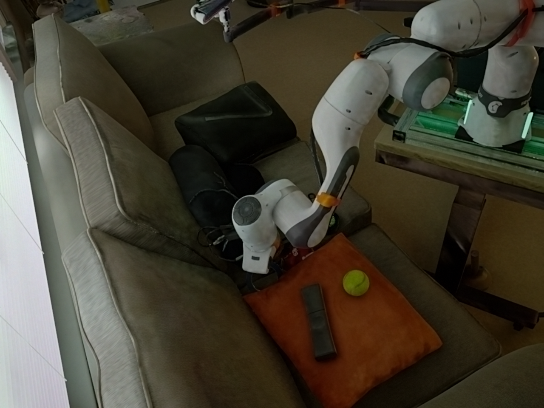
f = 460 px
| the long grey box at (322, 352) range from camera | 41 inches. |
| est. distance the long grey box at (322, 352) to the tennis ball at (353, 281) | 7 inches. |
| the spot at pixel (114, 181) depth (from camera) | 43 inches. |
| viewer distance to the tennis ball at (353, 281) | 44 inches. |
| the spot at pixel (522, 343)-to-spot at pixel (148, 88) depth gap | 17 inches. |
